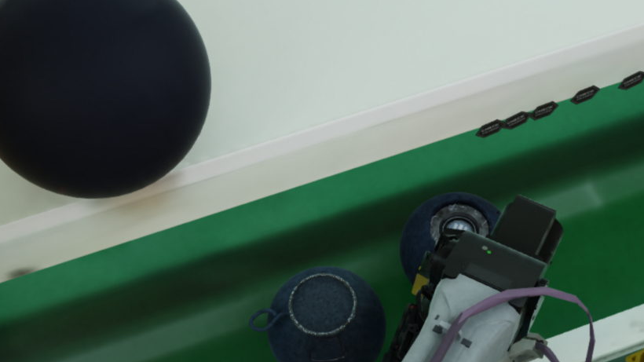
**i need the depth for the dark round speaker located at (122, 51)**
16.7 in

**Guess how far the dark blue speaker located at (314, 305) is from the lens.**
35.8 in

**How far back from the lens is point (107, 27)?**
16.7 in

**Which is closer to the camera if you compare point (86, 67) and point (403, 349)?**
point (86, 67)

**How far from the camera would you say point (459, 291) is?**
24.7 in

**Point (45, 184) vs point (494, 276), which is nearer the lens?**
point (45, 184)

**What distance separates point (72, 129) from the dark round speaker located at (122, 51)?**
1.8 in

